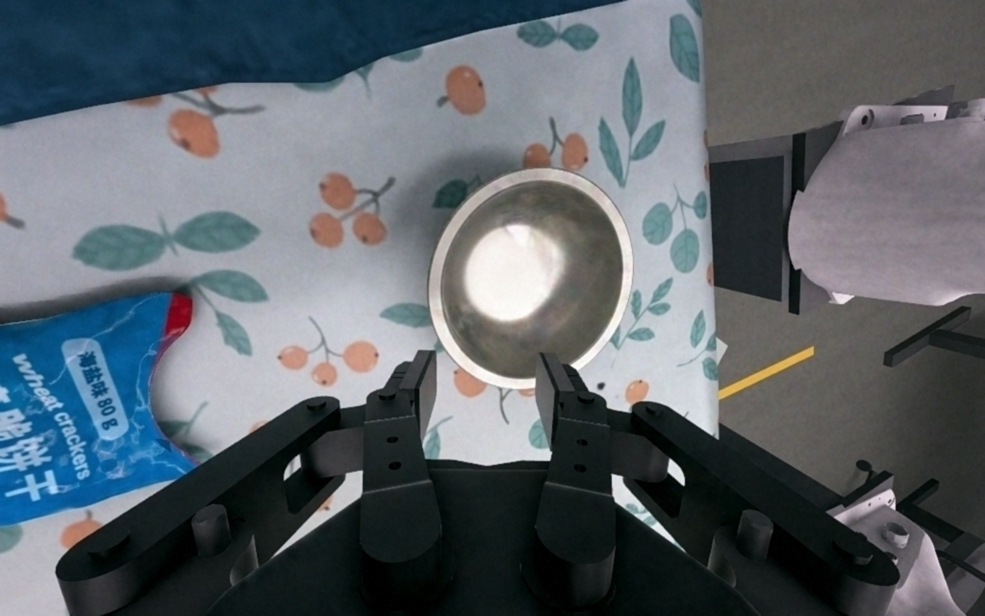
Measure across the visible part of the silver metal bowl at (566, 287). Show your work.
Physical size ≈ 13.5 cm
Edges: (530, 166), (530, 388)
Size in the image = 388 - 166 = 222 px
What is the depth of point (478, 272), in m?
0.262
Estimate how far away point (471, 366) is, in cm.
23.0
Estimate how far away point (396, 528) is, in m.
0.058
